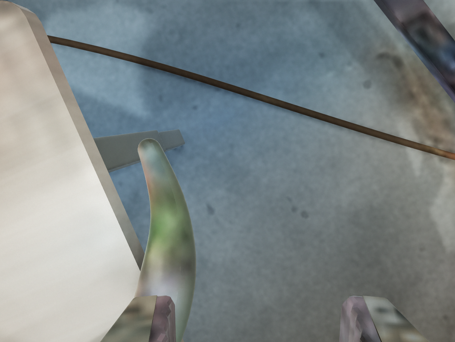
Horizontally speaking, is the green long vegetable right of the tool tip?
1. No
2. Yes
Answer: 1.
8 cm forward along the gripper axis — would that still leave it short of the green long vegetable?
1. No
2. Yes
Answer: 1.
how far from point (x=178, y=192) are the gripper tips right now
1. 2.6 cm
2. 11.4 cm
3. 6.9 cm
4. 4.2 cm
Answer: 3.
